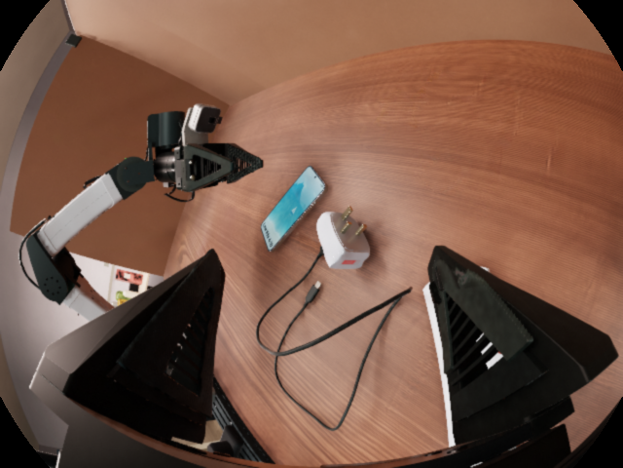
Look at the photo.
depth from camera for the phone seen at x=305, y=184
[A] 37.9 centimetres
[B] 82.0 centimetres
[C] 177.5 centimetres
[A]
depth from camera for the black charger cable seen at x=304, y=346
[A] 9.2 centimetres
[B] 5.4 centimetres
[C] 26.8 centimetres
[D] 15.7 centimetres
[D]
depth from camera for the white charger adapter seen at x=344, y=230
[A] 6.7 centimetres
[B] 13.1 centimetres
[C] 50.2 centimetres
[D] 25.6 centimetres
[D]
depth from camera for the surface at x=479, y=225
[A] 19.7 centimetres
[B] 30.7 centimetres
[A]
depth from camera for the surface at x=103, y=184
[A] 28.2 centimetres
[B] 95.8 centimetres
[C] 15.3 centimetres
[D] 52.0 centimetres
[A]
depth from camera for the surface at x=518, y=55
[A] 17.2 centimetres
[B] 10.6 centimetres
[A]
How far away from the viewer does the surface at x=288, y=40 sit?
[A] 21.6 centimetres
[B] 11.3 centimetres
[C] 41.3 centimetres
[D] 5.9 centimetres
[C]
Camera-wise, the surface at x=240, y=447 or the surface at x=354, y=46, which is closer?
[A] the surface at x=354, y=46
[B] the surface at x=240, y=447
[B]
